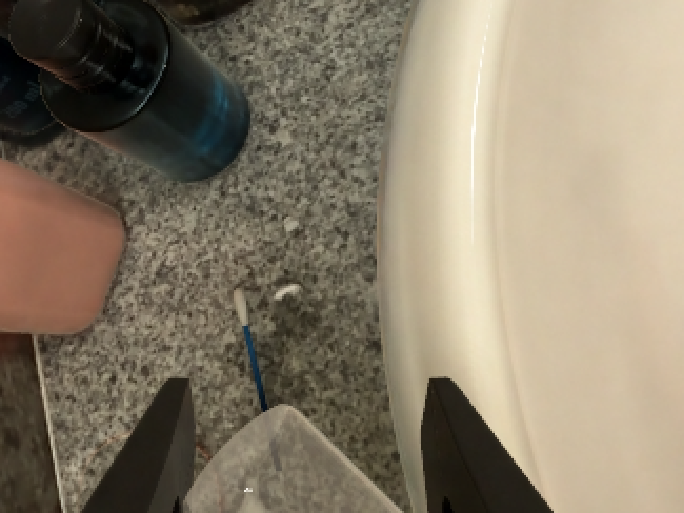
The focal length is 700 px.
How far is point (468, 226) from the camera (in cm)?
11.9
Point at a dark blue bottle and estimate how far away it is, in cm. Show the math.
Location: (142, 93)
Opposite edges: (109, 148), (193, 45)
Apparent span = √((193 − 109)² + (148 − 45)²) = 133 px
Real span ≈ 4.8 cm
Depth = focal length × real span / apparent span = 700 × 4.8 / 133 = 25.3 cm
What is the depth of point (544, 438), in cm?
12.3
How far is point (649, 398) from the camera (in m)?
0.17
